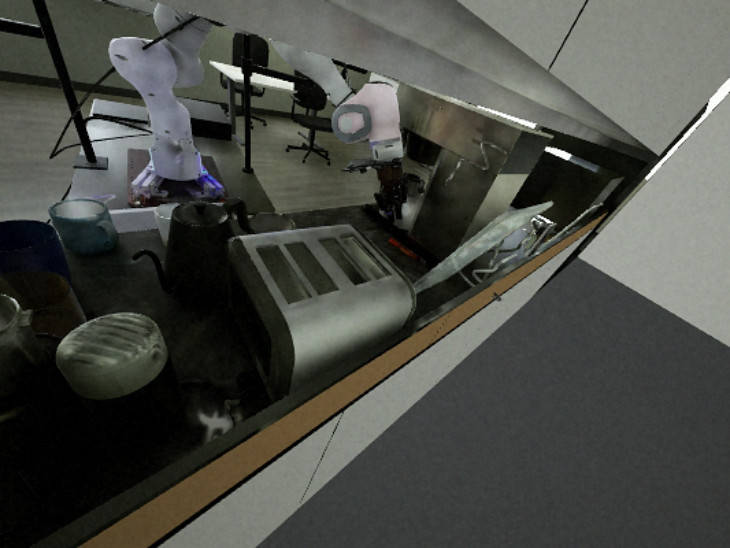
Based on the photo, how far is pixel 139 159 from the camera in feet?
3.721

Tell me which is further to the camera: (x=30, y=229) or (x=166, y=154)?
(x=166, y=154)

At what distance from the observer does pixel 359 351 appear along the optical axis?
18.43 inches

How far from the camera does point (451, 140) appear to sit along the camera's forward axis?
2.382 ft

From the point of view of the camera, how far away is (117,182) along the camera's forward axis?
39.45 inches

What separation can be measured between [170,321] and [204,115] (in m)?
1.460

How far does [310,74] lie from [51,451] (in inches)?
34.50

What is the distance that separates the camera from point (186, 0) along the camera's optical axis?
274 millimetres

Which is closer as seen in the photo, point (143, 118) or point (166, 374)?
point (166, 374)

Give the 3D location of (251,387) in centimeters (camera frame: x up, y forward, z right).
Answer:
(-19.2, 46.4, -18.6)

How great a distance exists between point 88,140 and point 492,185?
53.22 inches

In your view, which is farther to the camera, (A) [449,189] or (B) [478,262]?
(B) [478,262]

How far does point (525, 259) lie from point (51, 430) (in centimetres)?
108.3

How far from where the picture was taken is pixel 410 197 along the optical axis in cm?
96.1

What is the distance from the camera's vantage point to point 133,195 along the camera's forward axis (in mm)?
945

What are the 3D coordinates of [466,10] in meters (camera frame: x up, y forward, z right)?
(0.150, 0.152, 0.060)

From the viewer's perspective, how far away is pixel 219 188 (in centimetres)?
105.5
